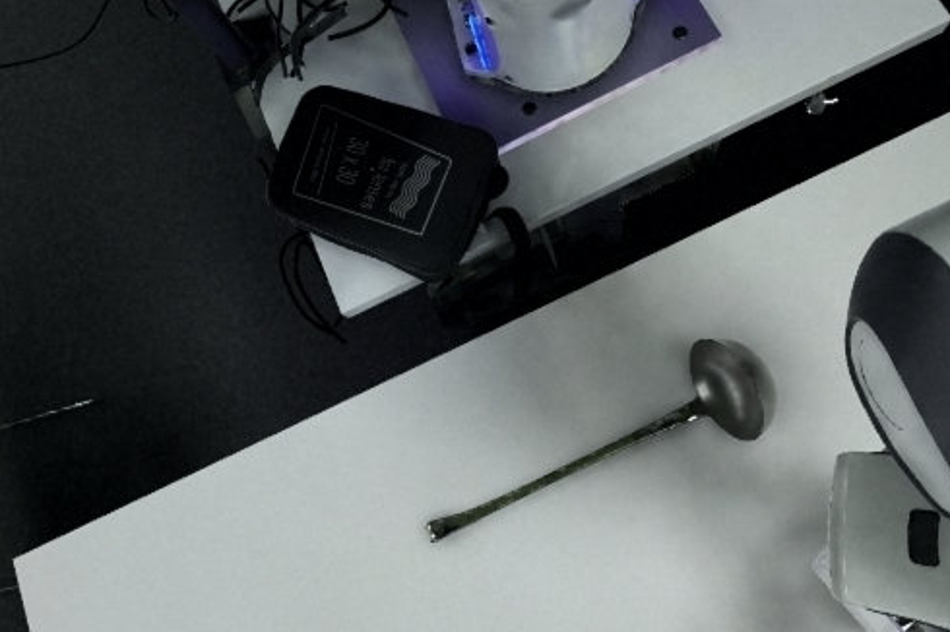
Please tell me how long the black case @ (x=413, y=187) is.
1: 93.6 cm 2: 199.2 cm 3: 20.7 cm 4: 44.0 cm
3: 20.7 cm

Find the true width of the black case @ (x=413, y=187).
1: 9.7 cm 2: 14.7 cm 3: 6.4 cm 4: 22.3 cm
2: 14.7 cm

How far into the scene is the black case @ (x=413, y=187), counting from the camera?
1: 34.2 cm 2: 70.2 cm
2: 70.2 cm

Work out how far the silver metal ladle @ (x=741, y=388) is from the camera's viewpoint.
1: 183.8 cm 2: 66.5 cm 3: 110.6 cm 4: 40.0 cm
2: 66.5 cm

